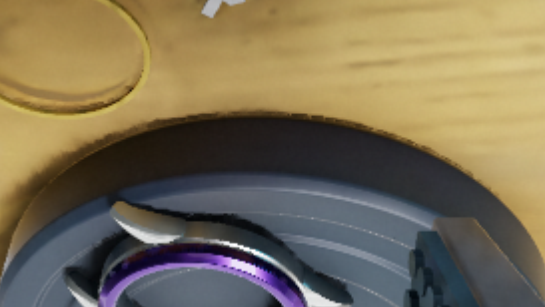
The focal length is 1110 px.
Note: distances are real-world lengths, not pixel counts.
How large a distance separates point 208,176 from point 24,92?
0.039m

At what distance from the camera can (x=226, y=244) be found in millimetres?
190

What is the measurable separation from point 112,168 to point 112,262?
17 mm

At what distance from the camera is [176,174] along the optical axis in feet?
0.629

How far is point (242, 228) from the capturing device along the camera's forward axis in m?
0.198

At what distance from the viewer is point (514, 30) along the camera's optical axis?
0.186 metres

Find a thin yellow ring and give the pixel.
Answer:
[116,4]

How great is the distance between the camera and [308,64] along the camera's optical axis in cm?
19.3

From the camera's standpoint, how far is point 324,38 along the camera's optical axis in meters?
0.189

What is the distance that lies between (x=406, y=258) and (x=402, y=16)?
44 mm

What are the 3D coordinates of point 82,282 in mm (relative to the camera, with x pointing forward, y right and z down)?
(206, -35, 24)

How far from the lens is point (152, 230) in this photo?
0.190 meters

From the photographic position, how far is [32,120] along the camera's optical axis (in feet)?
0.677

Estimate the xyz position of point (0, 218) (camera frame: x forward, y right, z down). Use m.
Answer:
(0.227, -0.056, 0.013)
